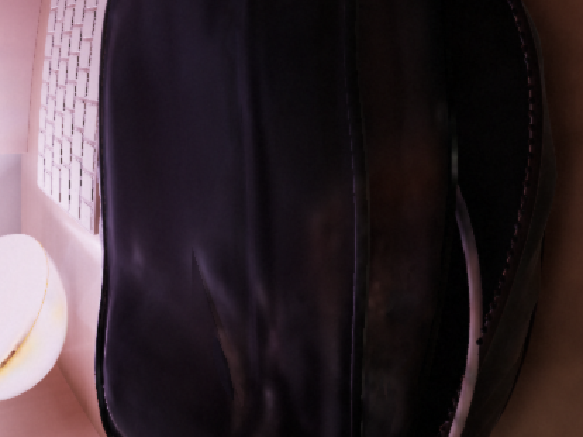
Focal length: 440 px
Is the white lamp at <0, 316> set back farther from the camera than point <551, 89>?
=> yes
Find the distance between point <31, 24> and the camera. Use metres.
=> It's 0.320 m away.
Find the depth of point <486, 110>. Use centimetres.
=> About 10.8 cm.
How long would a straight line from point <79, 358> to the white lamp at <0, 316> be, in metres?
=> Best guess: 0.082 m.
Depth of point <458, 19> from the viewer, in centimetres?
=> That's 10.8 cm.
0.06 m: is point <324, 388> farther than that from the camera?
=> yes
